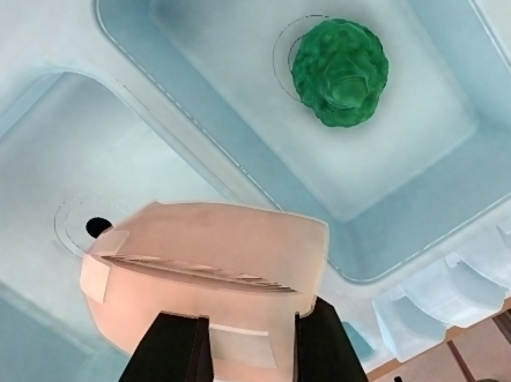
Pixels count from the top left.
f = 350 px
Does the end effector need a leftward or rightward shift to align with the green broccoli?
right
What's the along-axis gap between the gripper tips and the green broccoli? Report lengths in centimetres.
9.3 centimetres
